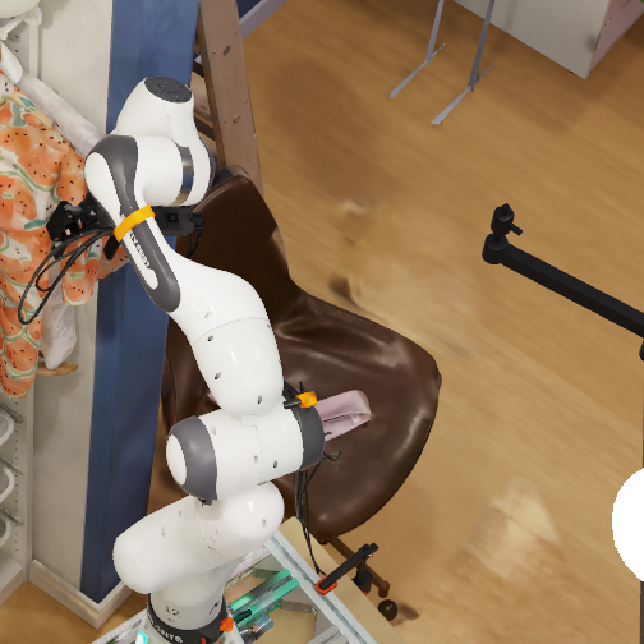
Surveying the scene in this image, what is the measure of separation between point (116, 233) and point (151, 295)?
99 millimetres

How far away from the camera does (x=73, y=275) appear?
3.486m

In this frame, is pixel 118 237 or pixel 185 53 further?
pixel 185 53

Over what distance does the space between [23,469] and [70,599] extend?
16.25 inches

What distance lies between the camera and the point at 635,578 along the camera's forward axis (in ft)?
15.783

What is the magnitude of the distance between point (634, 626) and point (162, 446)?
1.072 metres

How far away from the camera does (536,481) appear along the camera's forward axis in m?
4.924

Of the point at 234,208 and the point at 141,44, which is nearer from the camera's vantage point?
the point at 141,44

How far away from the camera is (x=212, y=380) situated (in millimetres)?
2998

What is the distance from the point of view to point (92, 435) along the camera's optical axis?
13.401 feet

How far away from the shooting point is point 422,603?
15.482 feet

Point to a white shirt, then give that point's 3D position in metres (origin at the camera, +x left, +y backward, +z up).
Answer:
(70, 123), at (0.373, -3.366, 0.295)

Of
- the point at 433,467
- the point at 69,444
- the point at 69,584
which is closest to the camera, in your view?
the point at 69,444

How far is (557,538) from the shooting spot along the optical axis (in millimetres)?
4846

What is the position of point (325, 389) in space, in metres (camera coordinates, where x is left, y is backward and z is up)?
(-0.006, -4.431, -0.131)

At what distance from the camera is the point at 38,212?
3.432 m

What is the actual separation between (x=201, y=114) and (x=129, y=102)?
4.105ft

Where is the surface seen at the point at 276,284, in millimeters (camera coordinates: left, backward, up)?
(90, -4473, 74)
